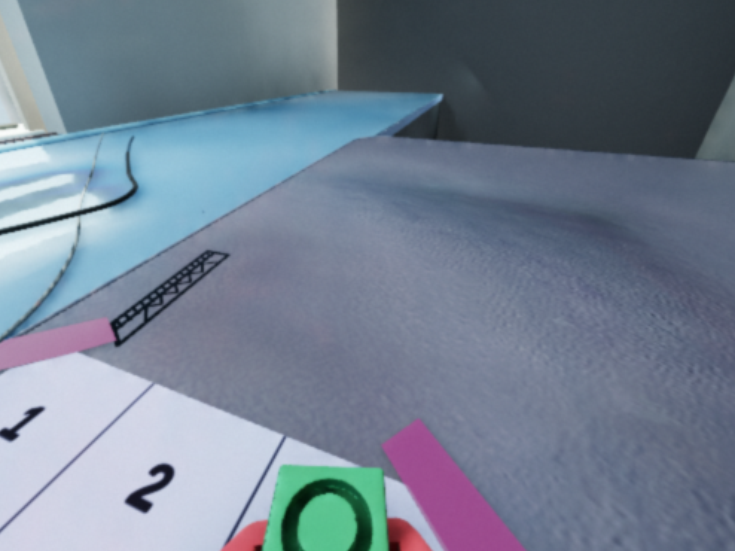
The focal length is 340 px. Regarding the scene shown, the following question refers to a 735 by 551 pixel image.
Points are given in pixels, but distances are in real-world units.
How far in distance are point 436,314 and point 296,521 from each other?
12.3 cm

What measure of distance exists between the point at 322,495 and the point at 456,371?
90mm

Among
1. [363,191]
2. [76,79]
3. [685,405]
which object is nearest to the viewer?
[685,405]

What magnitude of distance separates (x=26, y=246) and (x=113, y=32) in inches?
30.52

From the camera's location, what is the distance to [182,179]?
18.51 inches

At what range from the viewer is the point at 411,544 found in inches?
2.67

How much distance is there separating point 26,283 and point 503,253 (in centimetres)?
35.8

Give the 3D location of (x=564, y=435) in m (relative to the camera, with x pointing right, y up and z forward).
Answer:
(0.067, -0.053, 0.127)

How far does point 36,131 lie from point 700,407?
1108 mm

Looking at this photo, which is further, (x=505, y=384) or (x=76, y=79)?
(x=76, y=79)

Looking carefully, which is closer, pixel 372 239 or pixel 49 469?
pixel 49 469

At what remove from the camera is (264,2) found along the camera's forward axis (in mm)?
1194

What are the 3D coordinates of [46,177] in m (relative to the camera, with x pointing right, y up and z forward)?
(-0.476, 0.150, 0.461)

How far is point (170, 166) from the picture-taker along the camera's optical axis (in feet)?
1.73

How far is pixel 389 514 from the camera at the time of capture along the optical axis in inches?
4.07

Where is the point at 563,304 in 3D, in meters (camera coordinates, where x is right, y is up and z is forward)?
(0.103, -0.012, 0.189)

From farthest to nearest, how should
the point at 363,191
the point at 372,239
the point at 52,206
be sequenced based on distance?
1. the point at 52,206
2. the point at 363,191
3. the point at 372,239

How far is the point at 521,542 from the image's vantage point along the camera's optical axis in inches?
3.97

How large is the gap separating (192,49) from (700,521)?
4.289 feet

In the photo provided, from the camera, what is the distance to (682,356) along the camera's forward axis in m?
0.16

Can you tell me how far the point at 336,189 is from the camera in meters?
0.33

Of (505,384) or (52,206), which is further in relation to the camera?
(52,206)

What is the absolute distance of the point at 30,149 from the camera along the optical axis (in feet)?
1.97
